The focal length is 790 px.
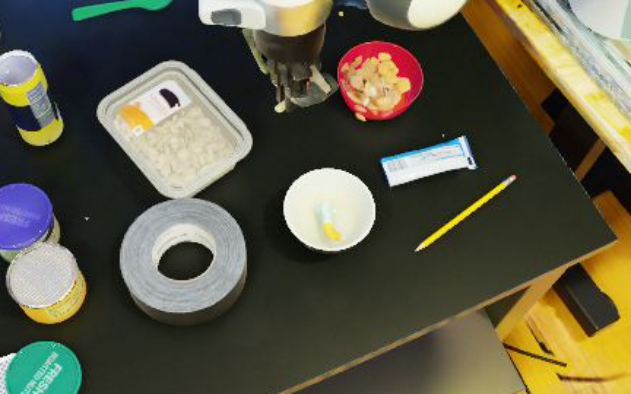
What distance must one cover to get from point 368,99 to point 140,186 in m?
0.34

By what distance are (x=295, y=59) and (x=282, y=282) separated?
1.057 ft

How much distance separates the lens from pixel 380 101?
44.05 inches

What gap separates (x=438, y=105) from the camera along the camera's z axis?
115.3 cm

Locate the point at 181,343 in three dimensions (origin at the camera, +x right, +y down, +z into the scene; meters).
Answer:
(-0.164, 0.180, 0.966)

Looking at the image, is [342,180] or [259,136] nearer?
[342,180]

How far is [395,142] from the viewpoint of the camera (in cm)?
111.9

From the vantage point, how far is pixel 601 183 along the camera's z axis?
1.81 m

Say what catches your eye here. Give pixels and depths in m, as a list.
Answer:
- grey tape roll [154,226]: 0.983 m
- clear plastic food container [187,118]: 1.040 m
- drink can [29,101]: 0.986 m
- red bowl [408,63]: 1.148 m

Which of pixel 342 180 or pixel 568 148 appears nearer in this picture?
pixel 342 180

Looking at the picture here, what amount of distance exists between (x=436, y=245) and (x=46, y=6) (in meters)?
0.69

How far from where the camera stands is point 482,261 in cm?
104.1

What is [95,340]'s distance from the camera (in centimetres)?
96.0

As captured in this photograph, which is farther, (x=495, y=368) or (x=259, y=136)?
(x=495, y=368)

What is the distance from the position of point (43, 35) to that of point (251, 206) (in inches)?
16.89

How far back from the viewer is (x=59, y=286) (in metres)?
0.93

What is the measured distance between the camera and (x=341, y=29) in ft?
3.96

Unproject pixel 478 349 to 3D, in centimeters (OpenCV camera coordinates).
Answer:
(26.0, 24.5, 128.6)
